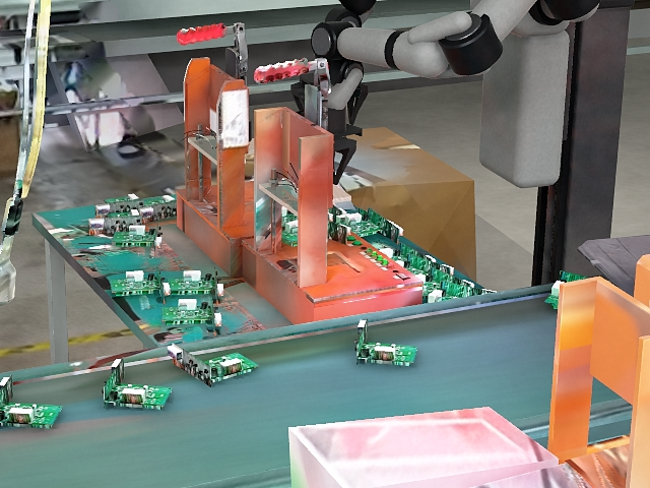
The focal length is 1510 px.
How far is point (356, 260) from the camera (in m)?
2.569
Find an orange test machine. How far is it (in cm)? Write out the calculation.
Location: (219, 103)
Endpoints: (214, 24), (214, 262)
Size in pixels = 262 − 24 = 238 px
Actual size ≈ 42.8 cm
Depth = focal length × actual size / size in pixels = 1510 × 42.8 / 238 = 271.5 cm
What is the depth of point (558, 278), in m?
2.856
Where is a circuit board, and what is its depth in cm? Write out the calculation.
Location: (233, 362)
Endpoints: (172, 362), (247, 373)
Size in pixels = √((247 − 172)² + (373 − 362)²) = 76 px
Actual size ≈ 11.5 cm
Depth = focal length × actual size / size in pixels = 1510 × 11.5 / 76 = 228.5 cm
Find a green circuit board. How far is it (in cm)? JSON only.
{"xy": [335, 231], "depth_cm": 265.2}
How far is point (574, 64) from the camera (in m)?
2.716
